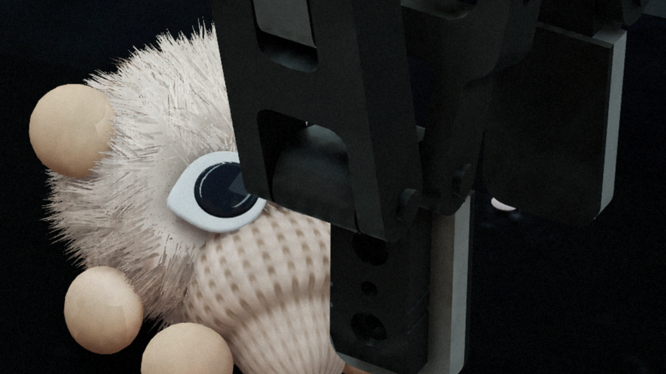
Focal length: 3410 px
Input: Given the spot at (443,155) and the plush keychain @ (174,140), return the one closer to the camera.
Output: spot at (443,155)
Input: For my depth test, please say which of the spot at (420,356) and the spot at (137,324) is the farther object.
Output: spot at (137,324)
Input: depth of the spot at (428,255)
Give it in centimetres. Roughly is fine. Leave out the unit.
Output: 53
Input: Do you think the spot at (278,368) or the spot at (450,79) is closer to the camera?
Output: spot at (450,79)
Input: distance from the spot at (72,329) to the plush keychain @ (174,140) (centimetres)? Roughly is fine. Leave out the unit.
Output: 4
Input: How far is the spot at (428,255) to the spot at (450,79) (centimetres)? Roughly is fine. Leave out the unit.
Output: 3
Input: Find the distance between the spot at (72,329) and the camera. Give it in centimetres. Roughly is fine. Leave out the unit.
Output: 63
